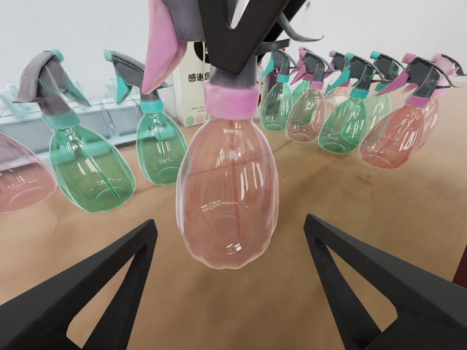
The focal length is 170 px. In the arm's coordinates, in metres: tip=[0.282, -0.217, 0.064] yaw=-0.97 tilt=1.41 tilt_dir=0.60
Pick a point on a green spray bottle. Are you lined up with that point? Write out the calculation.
Green spray bottle: at (87, 175)
Spot straight below the gripper: (231, 264)
Offset right in the image ≈ -0.178 m
Offset up in the image ≈ 0.106 m
Image right, in the arm's axes = (cos(yaw), sin(yaw)) = (cos(-0.97), sin(-0.97)) = (0.565, -0.825)
Image up, in the arm's axes = (-sin(yaw), cos(yaw)) = (0.825, 0.565)
Move = offset right × image right + offset up × image up = -0.178 × (0.565, -0.825) + 0.106 × (0.825, 0.565) = (-0.013, 0.207) m
Goal = tip + move = (0.282, -0.217) + (-0.013, 0.207) = (0.269, -0.010) m
Length of the move = √((-0.013)² + 0.207²) = 0.207 m
Lined up (within 0.02 m)? 0.207 ≥ 0.02, so no
